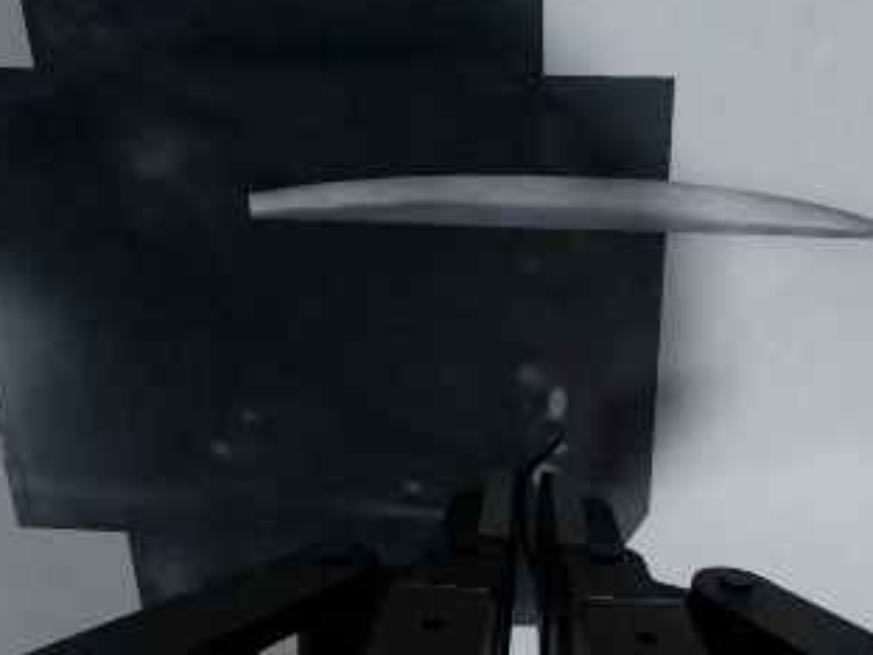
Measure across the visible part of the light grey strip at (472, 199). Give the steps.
Physical span ≈ 12.5 cm
Edge pixels: (263, 192), (855, 212)
Span in pixels = √((855 − 263)² + (212 − 192)²) = 592 px
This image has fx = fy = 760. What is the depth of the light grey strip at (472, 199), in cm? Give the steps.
Distance = focal length × physical span / span in pixels = 760 × 12.5 / 592 = 16.0 cm
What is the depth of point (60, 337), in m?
0.178
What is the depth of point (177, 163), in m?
0.164
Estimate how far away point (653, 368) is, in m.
0.170
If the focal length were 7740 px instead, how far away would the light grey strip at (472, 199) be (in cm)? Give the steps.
Distance = focal length × physical span / span in pixels = 7740 × 12.5 / 592 = 163.4 cm
